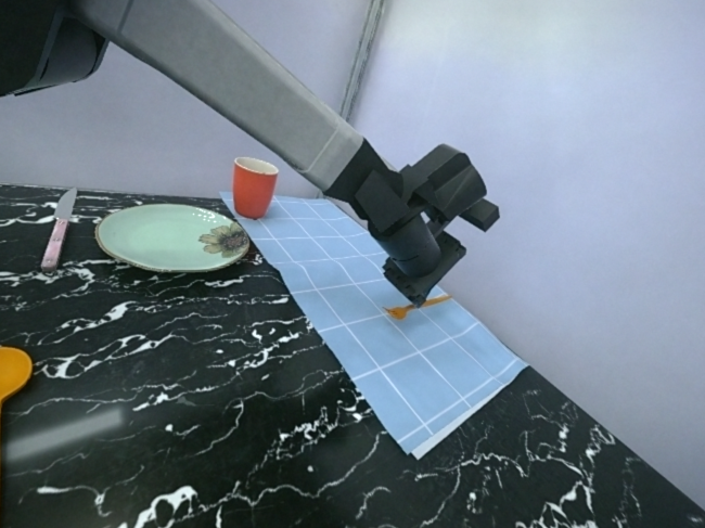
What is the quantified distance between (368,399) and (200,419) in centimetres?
17.2

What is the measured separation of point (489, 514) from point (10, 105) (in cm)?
83.4

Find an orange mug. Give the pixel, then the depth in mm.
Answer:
[258,191], 577 mm

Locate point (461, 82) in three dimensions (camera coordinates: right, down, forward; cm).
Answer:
(20.3, -33.7, 57.6)

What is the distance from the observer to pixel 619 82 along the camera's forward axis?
1.362 feet

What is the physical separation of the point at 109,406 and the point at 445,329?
44.6cm

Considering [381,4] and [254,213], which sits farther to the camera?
[381,4]

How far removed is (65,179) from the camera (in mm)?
552

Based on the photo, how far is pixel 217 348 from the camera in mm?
335

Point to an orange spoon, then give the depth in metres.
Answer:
[0,369], 0.242 metres

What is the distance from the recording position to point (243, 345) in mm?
350

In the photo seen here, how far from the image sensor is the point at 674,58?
0.378 m

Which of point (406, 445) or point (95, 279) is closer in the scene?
point (406, 445)

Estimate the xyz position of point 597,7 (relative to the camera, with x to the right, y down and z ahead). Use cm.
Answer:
(33.5, -35.1, 42.6)

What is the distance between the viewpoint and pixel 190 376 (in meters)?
0.297

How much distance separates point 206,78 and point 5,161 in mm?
558

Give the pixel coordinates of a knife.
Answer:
[54,244]

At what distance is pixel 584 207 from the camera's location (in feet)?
1.489

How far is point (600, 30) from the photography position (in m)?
0.426

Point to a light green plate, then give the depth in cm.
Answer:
(166, 230), 47.9 cm

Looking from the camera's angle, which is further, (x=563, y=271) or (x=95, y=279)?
(x=563, y=271)
